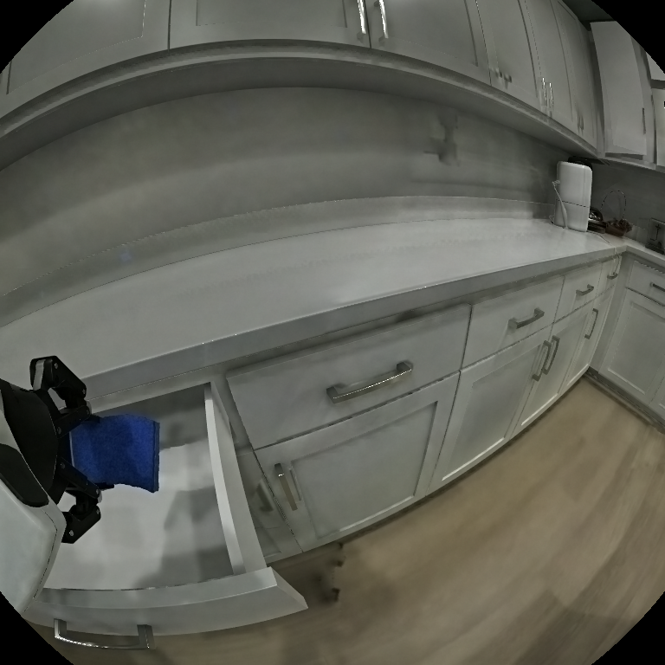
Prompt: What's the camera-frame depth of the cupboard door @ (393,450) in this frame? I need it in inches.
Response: 26.5 inches

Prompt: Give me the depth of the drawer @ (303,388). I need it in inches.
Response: 18.1 inches

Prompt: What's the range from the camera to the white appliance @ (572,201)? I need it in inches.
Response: 42.4 inches

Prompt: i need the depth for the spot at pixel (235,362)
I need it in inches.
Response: 16.2 inches

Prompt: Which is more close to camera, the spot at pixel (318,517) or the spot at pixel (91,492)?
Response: the spot at pixel (91,492)

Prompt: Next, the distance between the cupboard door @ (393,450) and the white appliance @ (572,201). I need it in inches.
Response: 62.2 inches

